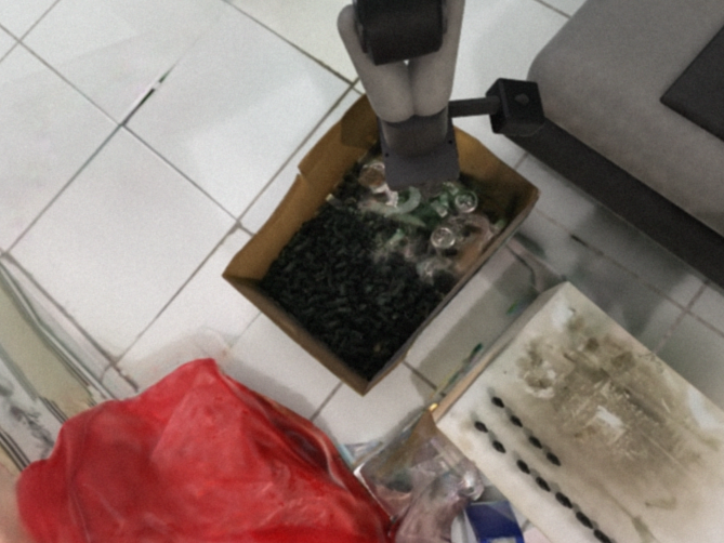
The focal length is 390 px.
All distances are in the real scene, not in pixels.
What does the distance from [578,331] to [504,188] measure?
0.21m

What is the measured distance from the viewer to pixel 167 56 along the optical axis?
29.31 inches

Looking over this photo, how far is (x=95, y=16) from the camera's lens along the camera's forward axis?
0.79 metres

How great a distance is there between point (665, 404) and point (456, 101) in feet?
1.31

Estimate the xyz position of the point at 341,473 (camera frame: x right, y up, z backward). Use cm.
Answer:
(-2.7, -27.3, -52.6)

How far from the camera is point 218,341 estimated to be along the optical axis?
2.036 feet

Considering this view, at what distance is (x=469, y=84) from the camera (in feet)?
2.13

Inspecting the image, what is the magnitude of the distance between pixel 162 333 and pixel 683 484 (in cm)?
71.4

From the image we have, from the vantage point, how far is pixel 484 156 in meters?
0.52

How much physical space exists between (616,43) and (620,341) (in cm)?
32.6

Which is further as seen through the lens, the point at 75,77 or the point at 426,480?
the point at 75,77

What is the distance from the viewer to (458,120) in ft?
2.10

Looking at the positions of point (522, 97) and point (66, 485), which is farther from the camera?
point (66, 485)

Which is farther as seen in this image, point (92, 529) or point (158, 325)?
point (158, 325)

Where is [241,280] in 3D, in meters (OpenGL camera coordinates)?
(-0.173, -0.014, -0.570)

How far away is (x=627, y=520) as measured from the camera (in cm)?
41.0

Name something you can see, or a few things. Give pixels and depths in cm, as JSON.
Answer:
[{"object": "crumpled plastic wrap", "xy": [413, 465], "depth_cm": 52.9}, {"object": "blue tape dispenser", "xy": [491, 538], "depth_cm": 44.5}, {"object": "cardboard box", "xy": [247, 273], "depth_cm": 57.0}]

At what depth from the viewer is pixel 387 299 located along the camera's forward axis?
1.874 ft
